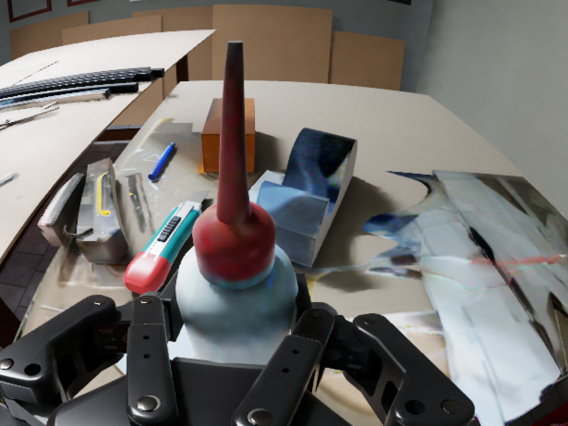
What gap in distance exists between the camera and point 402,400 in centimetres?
6.8

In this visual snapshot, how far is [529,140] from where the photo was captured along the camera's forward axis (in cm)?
133.7

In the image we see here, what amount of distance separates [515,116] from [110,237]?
1991mm

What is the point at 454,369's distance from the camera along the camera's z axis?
20.1 cm

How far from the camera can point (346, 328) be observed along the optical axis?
0.368 ft

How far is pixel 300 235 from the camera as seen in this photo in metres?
0.26

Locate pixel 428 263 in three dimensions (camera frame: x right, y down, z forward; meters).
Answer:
(0.140, 0.050, 0.282)

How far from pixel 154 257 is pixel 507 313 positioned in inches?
12.82

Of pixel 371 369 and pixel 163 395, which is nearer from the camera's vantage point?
pixel 163 395

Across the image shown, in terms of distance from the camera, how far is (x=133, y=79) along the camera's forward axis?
0.55 metres

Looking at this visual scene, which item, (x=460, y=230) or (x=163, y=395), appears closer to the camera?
(x=163, y=395)

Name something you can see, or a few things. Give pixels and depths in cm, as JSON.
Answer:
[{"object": "teal utility knife", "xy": [177, 225], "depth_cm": 28.5}, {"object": "long shiny bar", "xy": [87, 94], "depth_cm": 48.7}, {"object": "staple gun", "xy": [98, 246], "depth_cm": 24.4}, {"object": "dark blue tape dispenser", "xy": [300, 203], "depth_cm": 26.4}]

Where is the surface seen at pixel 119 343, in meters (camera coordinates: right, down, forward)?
(-0.063, 0.051, 0.103)

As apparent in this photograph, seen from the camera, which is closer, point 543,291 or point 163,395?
point 163,395

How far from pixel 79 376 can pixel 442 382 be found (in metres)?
0.12

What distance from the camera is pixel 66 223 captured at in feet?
0.85

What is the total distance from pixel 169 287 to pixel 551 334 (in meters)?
0.32

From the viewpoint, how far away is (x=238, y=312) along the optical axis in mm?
110
